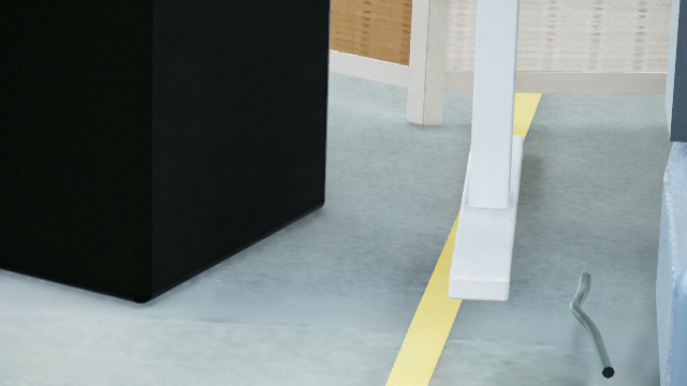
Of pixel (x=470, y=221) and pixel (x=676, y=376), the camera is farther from pixel (x=470, y=221).
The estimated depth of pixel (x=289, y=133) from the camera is 308 cm.
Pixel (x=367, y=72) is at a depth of 359 cm.
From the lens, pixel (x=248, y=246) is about 304 cm away.
